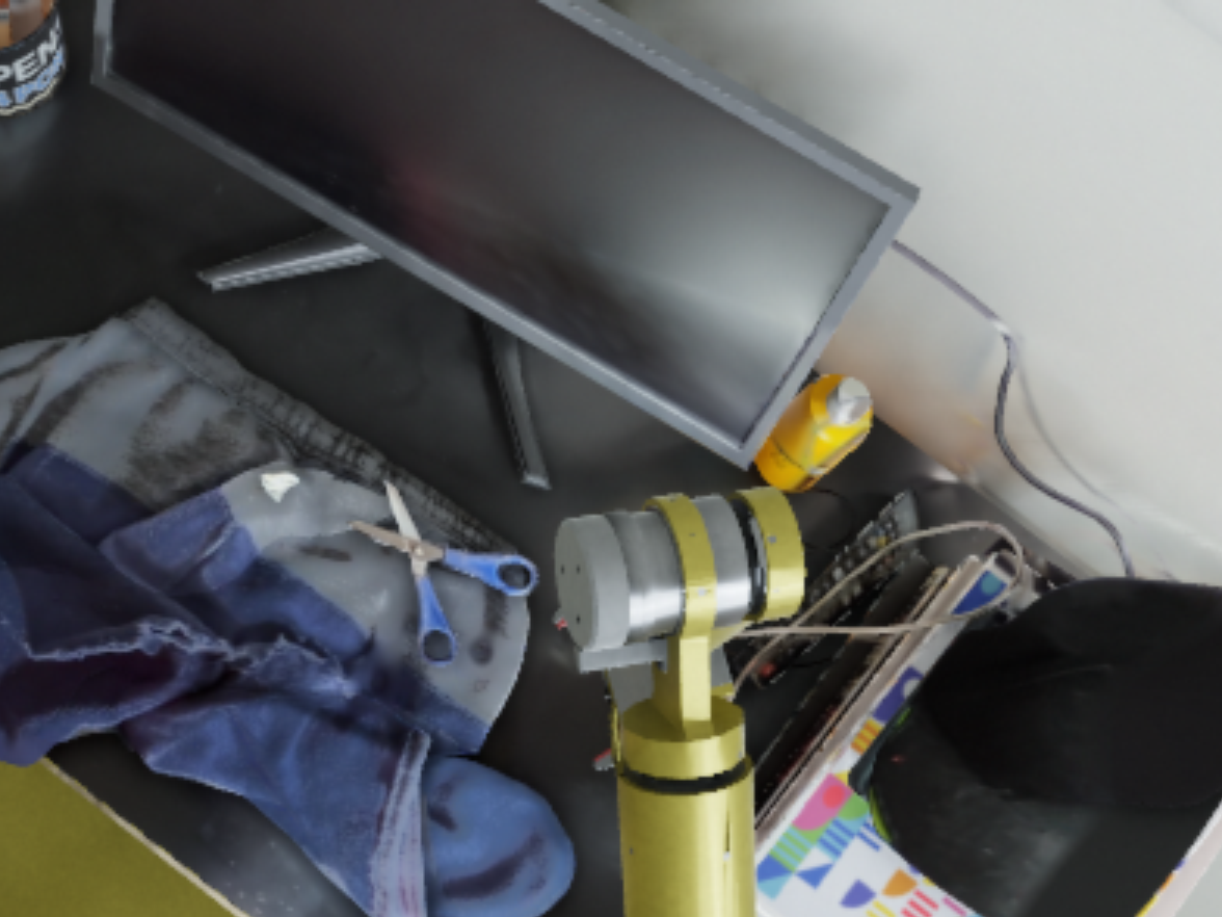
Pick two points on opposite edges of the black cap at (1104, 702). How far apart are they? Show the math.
Actual span ≈ 14.6 cm
Edges: (1083, 801), (1131, 577)
Span in the image = sqrt((1131 - 1083)^2 + (801 - 577)^2) = 229 px
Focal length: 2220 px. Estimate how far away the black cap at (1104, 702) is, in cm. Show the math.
Depth = focal length * actual span / span in the image = 2220 * 14.6 / 229 = 141.5 cm
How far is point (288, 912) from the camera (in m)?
1.492
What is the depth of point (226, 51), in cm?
138.2
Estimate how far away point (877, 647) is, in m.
1.483
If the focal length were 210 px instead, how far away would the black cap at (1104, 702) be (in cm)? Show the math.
Depth = focal length * actual span / span in the image = 210 * 14.6 / 229 = 13.4 cm
